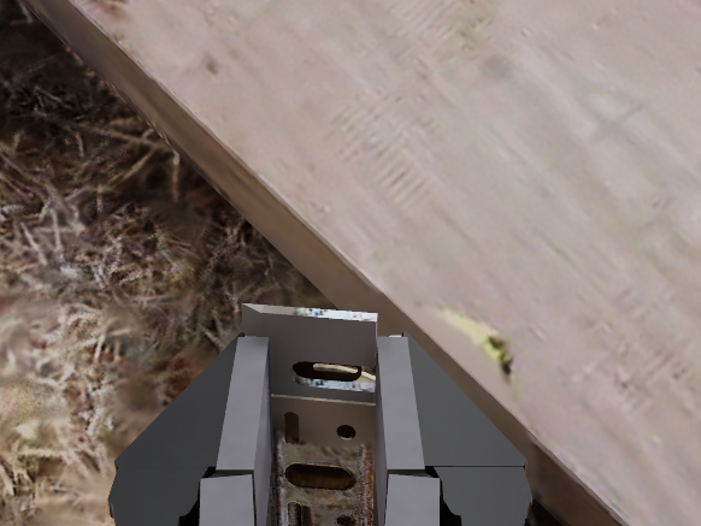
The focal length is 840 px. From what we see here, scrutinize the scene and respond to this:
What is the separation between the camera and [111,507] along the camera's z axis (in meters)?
0.13

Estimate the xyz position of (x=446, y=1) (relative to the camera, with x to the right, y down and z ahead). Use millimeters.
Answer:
(35, -94, 300)

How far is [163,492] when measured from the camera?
0.13 m

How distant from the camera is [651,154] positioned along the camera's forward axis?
0.28 metres

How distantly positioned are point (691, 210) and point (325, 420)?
0.534 ft

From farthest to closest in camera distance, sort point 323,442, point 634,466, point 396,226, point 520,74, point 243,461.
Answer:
point 520,74
point 396,226
point 634,466
point 323,442
point 243,461

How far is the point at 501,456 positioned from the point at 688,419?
0.454 feet

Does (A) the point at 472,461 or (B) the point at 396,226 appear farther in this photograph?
(B) the point at 396,226

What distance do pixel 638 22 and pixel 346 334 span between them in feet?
0.65

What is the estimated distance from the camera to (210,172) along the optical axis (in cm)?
32.5

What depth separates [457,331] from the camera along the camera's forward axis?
259 mm

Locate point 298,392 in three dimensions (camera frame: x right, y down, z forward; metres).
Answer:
(-0.011, 0.026, 0.171)

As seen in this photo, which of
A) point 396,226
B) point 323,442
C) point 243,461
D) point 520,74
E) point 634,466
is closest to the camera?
point 243,461

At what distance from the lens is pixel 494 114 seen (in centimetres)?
28.5

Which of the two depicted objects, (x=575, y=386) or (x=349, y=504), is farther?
(x=575, y=386)

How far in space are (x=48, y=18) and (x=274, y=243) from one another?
0.14 meters

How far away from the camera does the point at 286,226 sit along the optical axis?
29.5cm

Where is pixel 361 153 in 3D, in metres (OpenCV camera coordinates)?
(0.004, -0.037, 0.279)

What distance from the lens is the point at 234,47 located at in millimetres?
291

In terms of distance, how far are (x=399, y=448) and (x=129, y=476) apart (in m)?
0.04

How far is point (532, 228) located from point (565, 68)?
0.205ft

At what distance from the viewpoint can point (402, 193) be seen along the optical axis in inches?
10.81

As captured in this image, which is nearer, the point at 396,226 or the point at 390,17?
the point at 396,226
